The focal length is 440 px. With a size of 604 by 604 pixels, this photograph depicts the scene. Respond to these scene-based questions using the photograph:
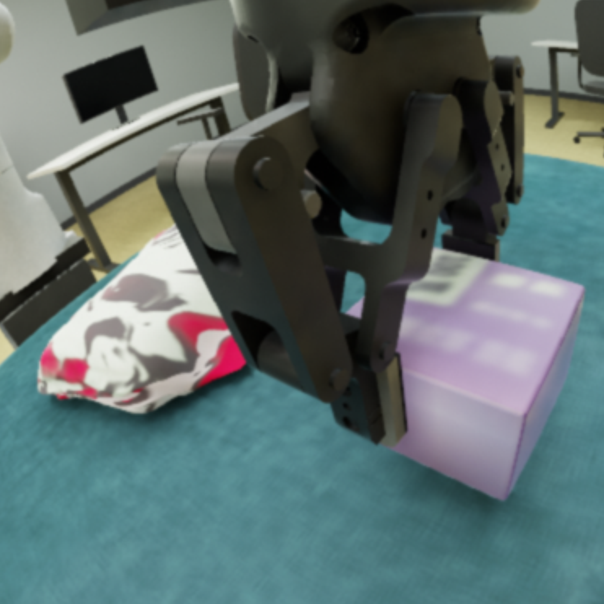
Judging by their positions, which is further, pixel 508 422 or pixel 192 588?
pixel 192 588

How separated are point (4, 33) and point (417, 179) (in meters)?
0.606

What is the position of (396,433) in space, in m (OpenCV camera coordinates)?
(0.029, 0.040, 0.129)

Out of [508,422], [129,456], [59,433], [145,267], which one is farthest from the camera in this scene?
[145,267]

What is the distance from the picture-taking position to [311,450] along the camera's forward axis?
0.677ft

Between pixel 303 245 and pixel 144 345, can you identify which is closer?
pixel 303 245

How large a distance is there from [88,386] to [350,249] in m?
0.219

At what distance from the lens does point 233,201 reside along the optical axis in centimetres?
6.6

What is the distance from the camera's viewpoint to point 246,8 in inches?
3.20

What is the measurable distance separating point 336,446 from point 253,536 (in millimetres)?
59

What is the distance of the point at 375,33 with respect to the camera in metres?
0.078

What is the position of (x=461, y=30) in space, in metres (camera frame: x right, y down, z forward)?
(0.041, -0.076, 0.101)

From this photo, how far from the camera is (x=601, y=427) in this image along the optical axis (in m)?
0.171

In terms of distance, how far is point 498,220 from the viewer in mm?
148

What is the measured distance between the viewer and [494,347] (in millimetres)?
118

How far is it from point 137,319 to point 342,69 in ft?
0.692

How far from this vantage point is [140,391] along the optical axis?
0.237 metres
